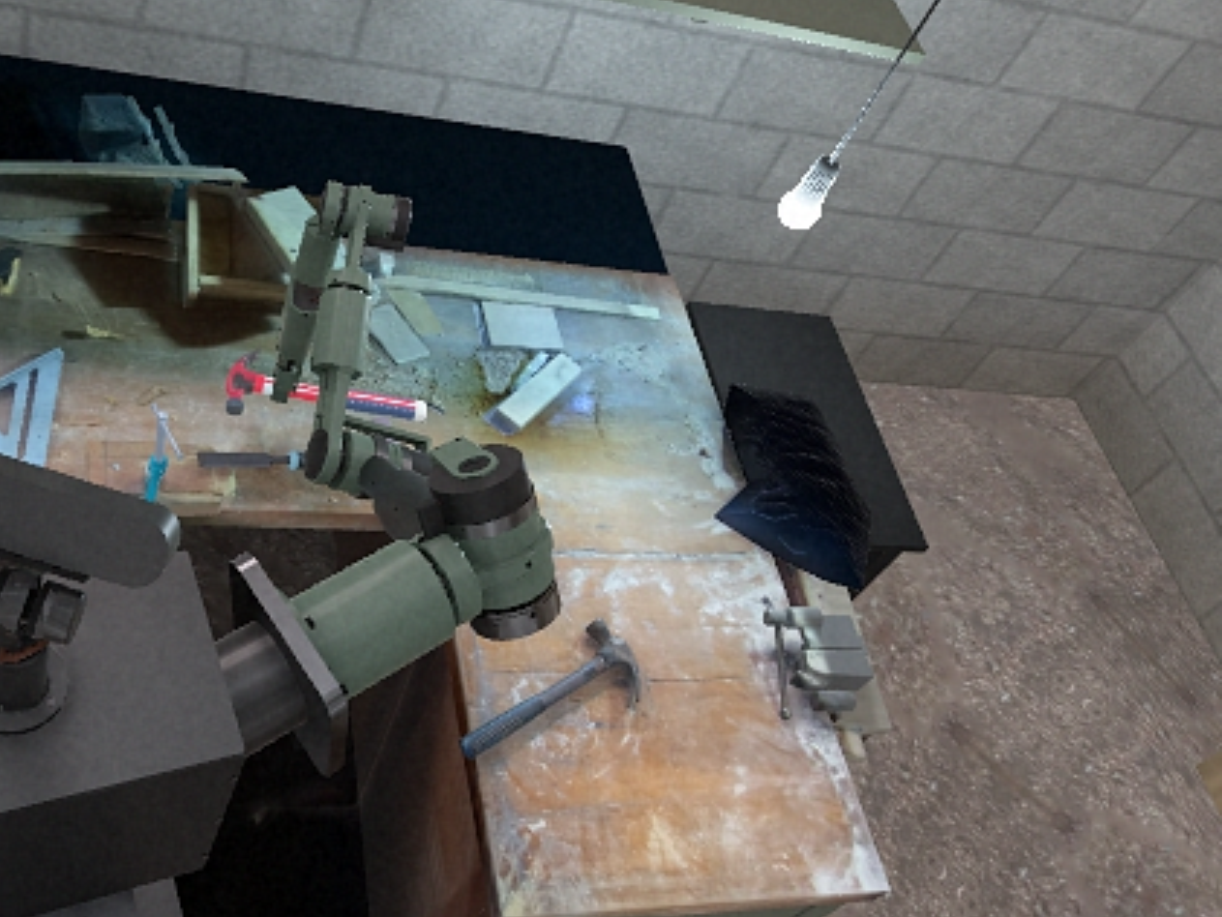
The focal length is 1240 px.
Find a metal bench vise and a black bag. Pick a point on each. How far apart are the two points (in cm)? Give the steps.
Metal bench vise: at (825, 636), depth ~ 182.3 cm
Black bag: at (819, 512), depth ~ 201.3 cm
Gap in the image plane ~ 17.3 cm
Depth gap = 201.3 - 182.3 = 19.0 cm
Distance = sqrt(gap in the image plane**2 + depth gap**2) = sqrt(17.3**2 + 19.0**2) = 25.7 cm
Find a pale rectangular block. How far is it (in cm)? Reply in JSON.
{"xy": [538, 387], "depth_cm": 200.7}
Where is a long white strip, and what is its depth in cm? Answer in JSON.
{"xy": [576, 303], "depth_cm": 217.4}
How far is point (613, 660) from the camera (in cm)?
171.5
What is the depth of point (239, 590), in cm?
98.5
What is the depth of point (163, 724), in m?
0.836
